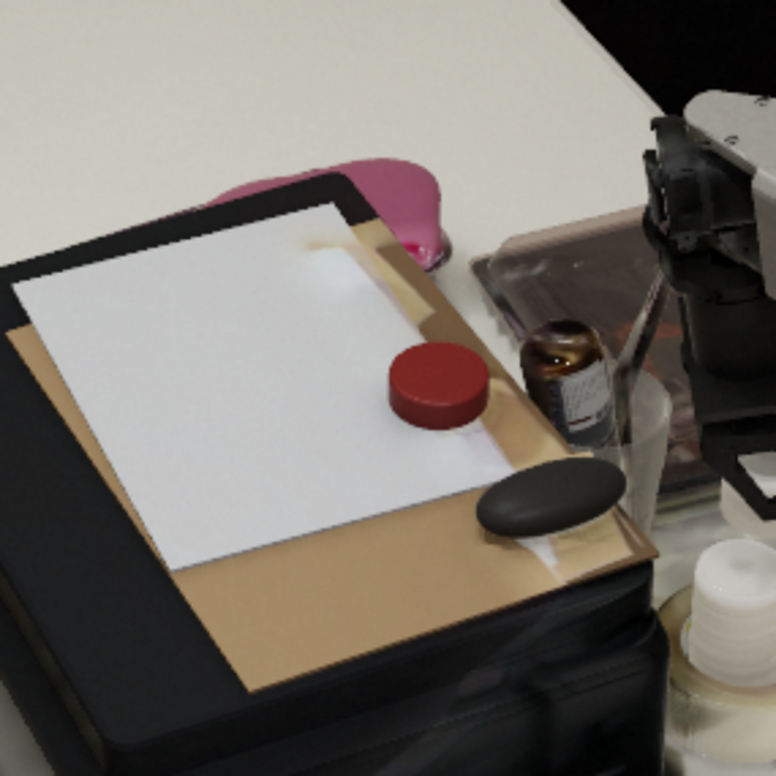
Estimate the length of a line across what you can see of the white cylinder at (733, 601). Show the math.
Real size ≈ 5.9 cm
Edge pixels: (733, 539), (733, 639)
Size in pixels = 639 - 539 = 100 px
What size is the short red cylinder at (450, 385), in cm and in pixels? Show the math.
Real size ≈ 5.9 cm
Edge pixels: (387, 385), (490, 385)
Size in pixels = 490 - 387 = 103 px
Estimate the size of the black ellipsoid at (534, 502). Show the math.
Real size ≈ 8.7 cm
Edge pixels: (479, 521), (623, 473)
Size in pixels = √((623 - 479)² + (521 - 473)²) = 152 px
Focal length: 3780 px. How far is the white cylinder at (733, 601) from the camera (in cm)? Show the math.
Distance = focal length × real size / size in pixels = 3780 × 5.9 / 100 = 223.0 cm
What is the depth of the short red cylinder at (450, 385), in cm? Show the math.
Distance = focal length × real size / size in pixels = 3780 × 5.9 / 103 = 216.5 cm
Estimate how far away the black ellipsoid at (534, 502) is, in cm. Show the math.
Distance = focal length × real size / size in pixels = 3780 × 8.7 / 152 = 216.4 cm
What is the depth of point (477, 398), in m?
2.16
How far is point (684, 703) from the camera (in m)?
2.17
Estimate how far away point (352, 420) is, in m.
2.18
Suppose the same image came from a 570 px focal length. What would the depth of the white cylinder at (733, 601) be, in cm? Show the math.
Distance = focal length × real size / size in pixels = 570 × 5.9 / 100 = 33.6 cm
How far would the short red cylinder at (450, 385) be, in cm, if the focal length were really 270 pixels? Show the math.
Distance = focal length × real size / size in pixels = 270 × 5.9 / 103 = 15.5 cm
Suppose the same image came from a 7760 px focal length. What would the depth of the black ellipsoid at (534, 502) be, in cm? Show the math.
Distance = focal length × real size / size in pixels = 7760 × 8.7 / 152 = 444.2 cm
